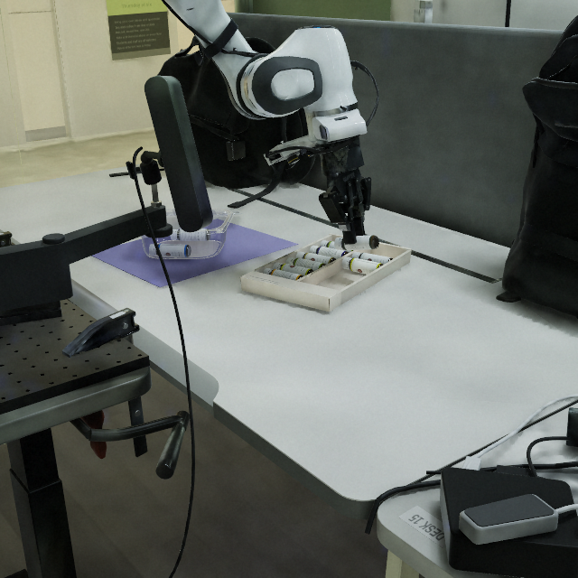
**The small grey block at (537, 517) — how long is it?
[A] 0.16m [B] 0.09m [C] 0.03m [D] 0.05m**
[B]

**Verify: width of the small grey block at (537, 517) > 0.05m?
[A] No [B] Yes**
[A]

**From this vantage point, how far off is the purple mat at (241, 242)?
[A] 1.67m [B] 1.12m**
[A]

